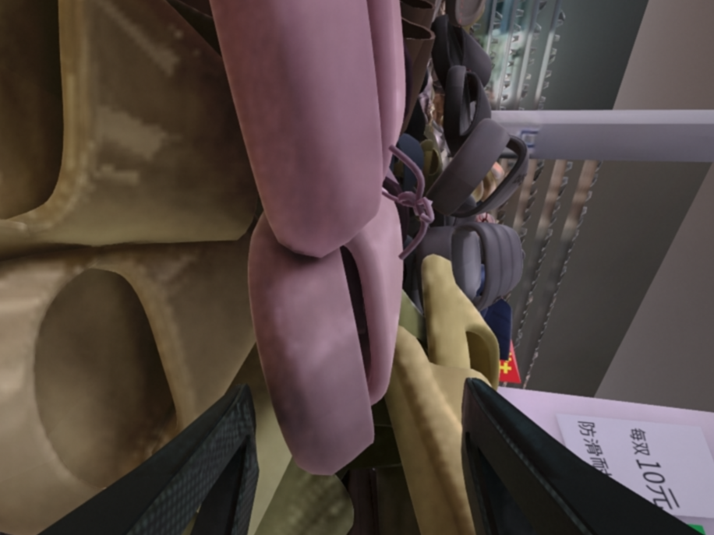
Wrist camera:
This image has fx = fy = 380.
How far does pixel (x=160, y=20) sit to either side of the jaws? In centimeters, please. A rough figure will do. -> Roughly 6 centimeters to the left for pixel (x=160, y=20).
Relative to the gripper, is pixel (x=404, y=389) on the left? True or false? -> False.
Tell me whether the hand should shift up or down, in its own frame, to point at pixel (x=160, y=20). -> Go up.
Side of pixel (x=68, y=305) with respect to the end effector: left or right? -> Left, that's it.
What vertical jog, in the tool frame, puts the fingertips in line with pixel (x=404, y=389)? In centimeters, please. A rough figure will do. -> You'd move 10 centimeters down.
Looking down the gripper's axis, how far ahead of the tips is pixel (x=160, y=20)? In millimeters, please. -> That'd be 73 millimeters.
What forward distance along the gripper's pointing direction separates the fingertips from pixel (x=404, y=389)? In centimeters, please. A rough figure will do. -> That'd be 11 centimeters.
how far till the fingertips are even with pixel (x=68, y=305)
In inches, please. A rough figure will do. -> Pixel (x=68, y=305): 1 inch.
